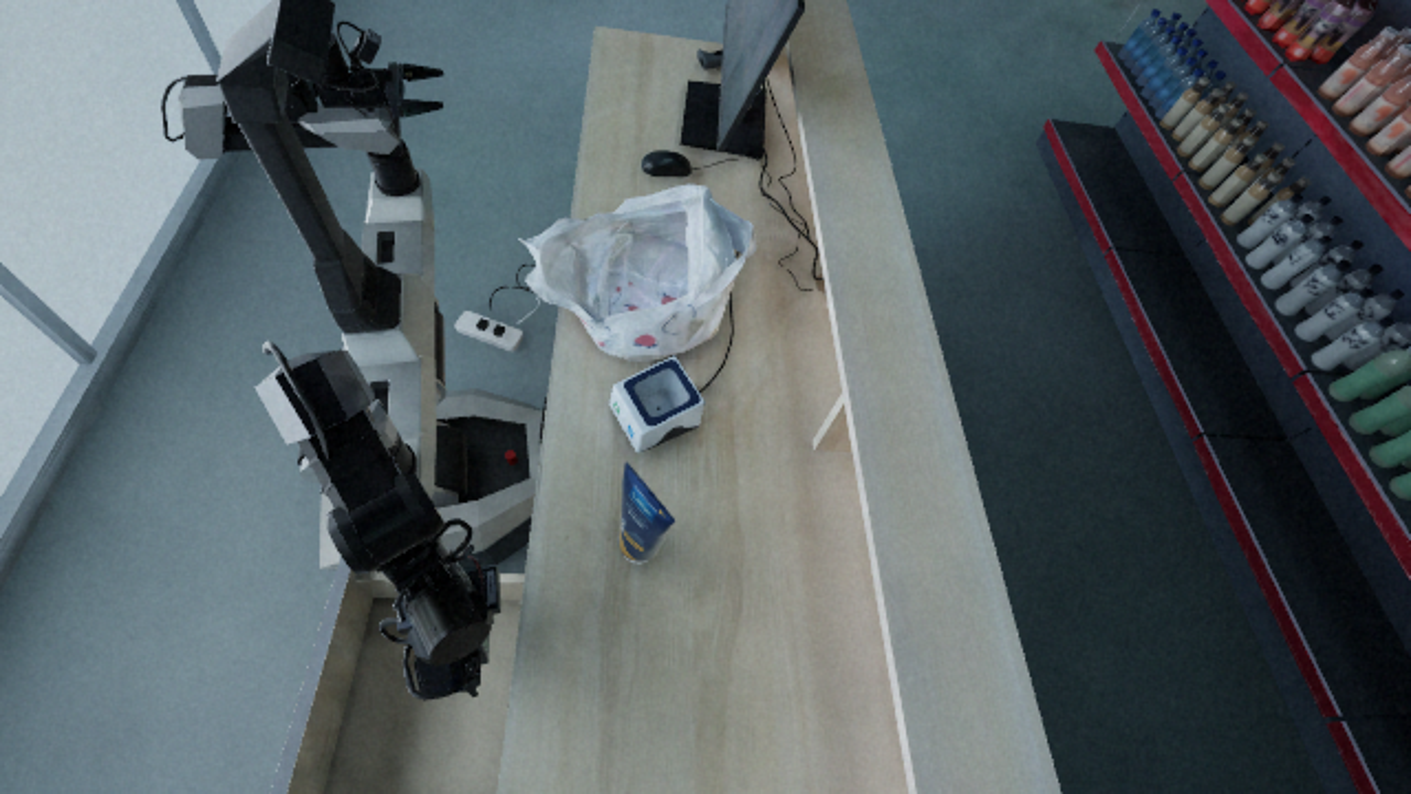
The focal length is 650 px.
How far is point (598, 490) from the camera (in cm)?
93.2
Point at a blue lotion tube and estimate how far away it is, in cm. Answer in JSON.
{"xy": [638, 537], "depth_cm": 80.2}
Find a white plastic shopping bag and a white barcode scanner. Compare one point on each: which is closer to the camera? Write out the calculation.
White plastic shopping bag: at (664, 290), depth ≈ 114.5 cm
White barcode scanner: at (662, 411), depth ≈ 94.6 cm
Depths: 94.6 < 114.5
Answer: white barcode scanner
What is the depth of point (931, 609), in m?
0.723
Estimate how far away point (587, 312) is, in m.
1.063
